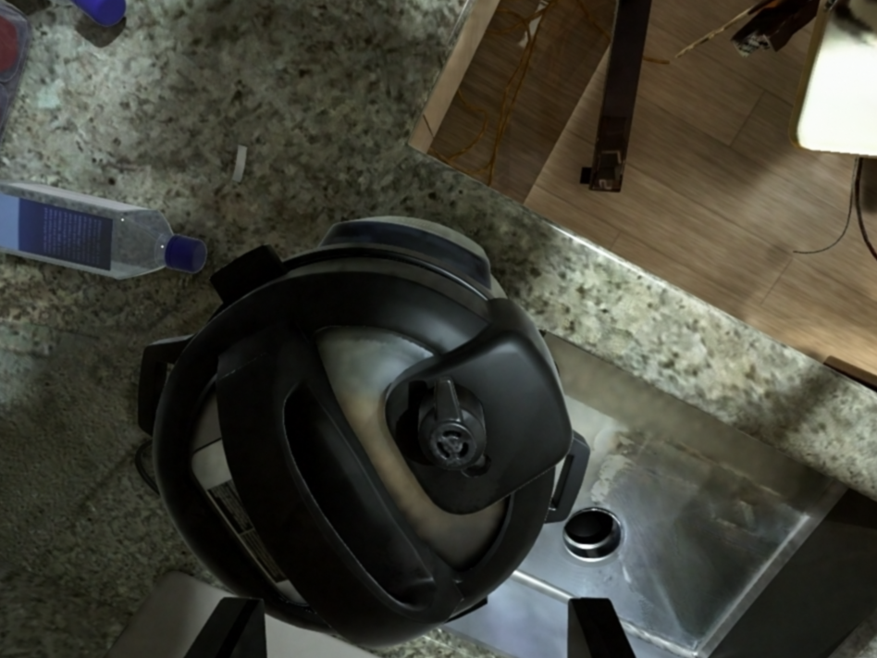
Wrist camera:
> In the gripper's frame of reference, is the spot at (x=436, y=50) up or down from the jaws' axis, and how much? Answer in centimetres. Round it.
It's 24 centimetres up in the gripper's frame.
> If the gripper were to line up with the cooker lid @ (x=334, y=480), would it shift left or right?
It's left for the cooker lid @ (x=334, y=480).
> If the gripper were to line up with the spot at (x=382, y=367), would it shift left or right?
It's left for the spot at (x=382, y=367).
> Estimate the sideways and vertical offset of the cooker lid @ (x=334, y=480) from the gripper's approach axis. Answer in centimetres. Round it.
Shift 5 centimetres left and 4 centimetres down.
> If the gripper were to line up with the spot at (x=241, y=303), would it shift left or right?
It's left for the spot at (x=241, y=303).
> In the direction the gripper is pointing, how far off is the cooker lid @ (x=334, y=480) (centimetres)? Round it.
13 centimetres.
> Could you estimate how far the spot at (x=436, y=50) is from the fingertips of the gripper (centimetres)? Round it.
I estimate 43 centimetres.
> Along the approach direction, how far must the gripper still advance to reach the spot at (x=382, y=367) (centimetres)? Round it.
About 15 centimetres.
